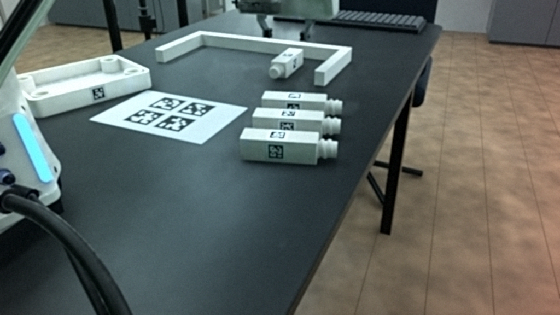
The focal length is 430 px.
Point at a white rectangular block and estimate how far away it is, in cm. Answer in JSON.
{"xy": [258, 147], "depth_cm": 55.5}
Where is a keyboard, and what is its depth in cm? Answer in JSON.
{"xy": [394, 21], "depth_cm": 119.1}
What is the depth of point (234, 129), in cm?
65.0
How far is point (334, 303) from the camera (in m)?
1.289
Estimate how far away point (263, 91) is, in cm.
78.7
